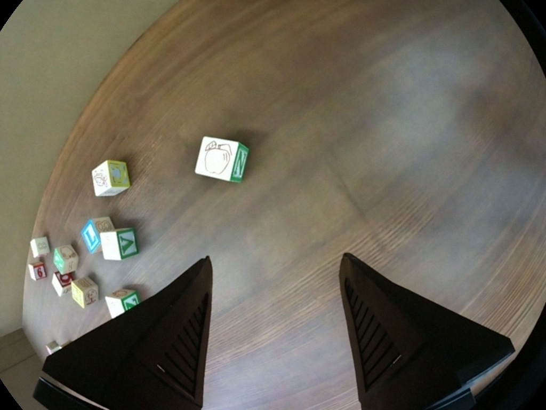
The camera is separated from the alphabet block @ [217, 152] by 16.0 centimeters.
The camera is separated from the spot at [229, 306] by 19.9 centimeters.
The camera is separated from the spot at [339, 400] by 18.8 centimeters.
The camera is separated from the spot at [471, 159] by 15.4 centimeters.
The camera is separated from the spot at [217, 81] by 18.8 centimeters.
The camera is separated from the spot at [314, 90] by 17.5 centimeters.
